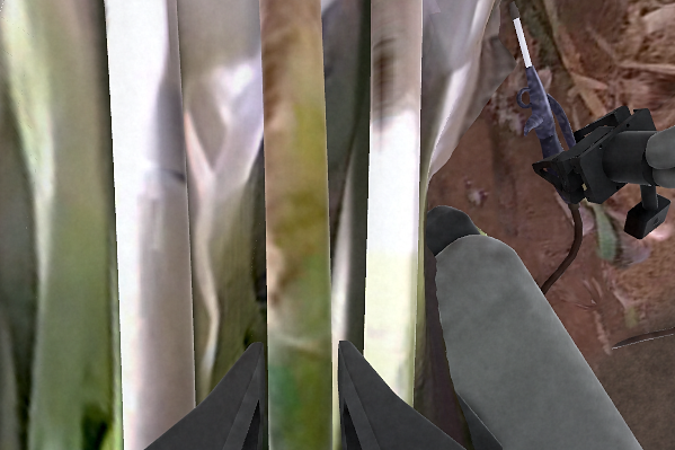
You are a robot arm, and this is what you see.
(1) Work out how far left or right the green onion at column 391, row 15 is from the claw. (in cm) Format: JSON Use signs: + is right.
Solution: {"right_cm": 4}
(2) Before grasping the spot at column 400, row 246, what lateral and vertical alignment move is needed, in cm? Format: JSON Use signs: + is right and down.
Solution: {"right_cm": 4, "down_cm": -1}
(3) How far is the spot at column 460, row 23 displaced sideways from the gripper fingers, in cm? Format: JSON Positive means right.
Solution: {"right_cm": 7}
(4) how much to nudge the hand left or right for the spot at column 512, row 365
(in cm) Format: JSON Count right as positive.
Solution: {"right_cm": 21}
